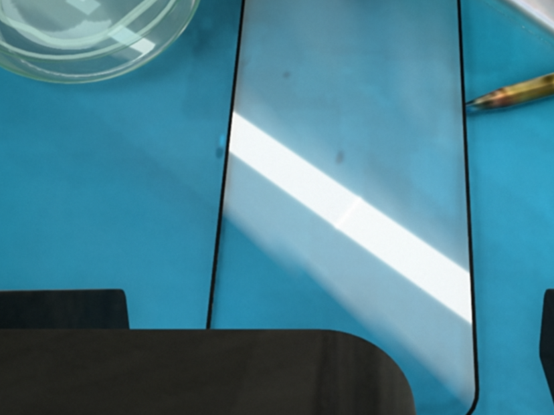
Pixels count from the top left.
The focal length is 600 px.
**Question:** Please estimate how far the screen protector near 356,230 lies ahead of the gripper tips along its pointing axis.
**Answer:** Approx. 2.1 inches.

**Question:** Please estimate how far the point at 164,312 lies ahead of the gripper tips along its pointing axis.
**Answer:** Approx. 1.7 inches.

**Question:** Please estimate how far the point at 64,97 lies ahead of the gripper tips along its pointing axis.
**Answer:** Approx. 3.2 inches.

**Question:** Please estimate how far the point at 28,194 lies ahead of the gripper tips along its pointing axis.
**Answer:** Approx. 2.5 inches.

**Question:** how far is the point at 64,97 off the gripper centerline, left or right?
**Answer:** Close to 3.4 inches left.

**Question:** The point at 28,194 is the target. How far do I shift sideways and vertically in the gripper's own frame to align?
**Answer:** You'd move 3.6 inches left and 0.4 inches up.

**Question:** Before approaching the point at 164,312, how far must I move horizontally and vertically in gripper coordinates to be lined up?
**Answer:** You'd move 1.9 inches left and 0.7 inches down.

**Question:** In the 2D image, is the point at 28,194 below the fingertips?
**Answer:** No.

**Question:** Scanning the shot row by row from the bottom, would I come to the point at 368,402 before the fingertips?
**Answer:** Yes.

